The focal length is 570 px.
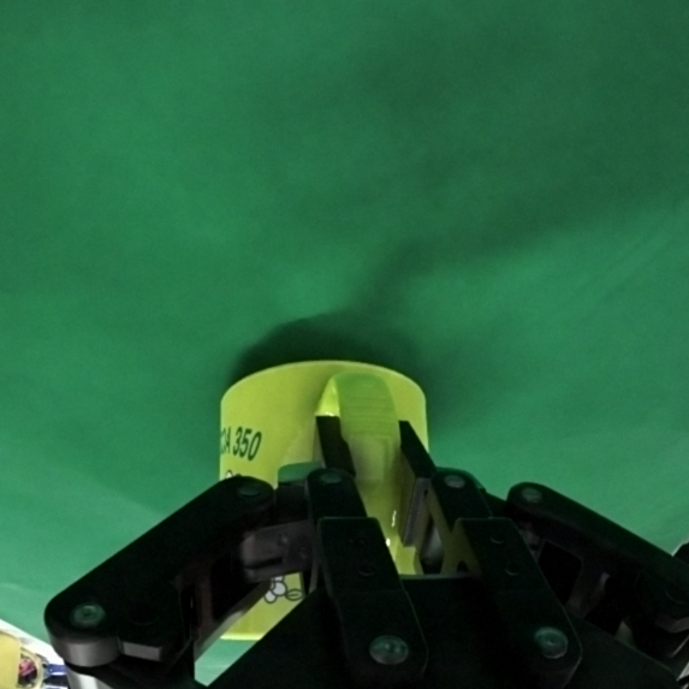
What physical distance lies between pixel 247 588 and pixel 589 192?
16.7 cm

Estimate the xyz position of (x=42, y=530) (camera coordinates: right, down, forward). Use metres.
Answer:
(-0.200, 0.119, 0.324)

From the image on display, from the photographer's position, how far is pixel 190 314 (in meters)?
0.209

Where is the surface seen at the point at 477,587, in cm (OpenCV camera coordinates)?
(2.4, 4.1, 9.1)

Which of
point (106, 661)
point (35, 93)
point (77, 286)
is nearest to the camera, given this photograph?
point (106, 661)

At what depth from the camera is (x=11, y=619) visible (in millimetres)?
467

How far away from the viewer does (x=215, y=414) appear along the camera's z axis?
0.828 ft

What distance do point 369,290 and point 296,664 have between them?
0.152m

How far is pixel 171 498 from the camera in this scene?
0.969 ft

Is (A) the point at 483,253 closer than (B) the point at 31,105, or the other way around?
(B) the point at 31,105

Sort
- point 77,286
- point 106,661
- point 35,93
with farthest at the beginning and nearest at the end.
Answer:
point 77,286
point 35,93
point 106,661

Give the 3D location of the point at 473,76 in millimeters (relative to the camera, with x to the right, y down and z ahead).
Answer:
(39, -79, 152)

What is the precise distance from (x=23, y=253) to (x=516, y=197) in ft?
0.556

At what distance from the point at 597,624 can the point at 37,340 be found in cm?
21.7

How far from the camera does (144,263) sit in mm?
189

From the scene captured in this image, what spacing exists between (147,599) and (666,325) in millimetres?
240

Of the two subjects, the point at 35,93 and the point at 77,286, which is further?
the point at 77,286

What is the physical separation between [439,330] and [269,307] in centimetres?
6.8

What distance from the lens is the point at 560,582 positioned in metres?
0.124

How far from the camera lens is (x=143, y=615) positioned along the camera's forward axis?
7.5 cm

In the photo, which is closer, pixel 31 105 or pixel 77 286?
pixel 31 105

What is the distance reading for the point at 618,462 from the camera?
0.315 meters

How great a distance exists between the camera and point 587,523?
11.5cm
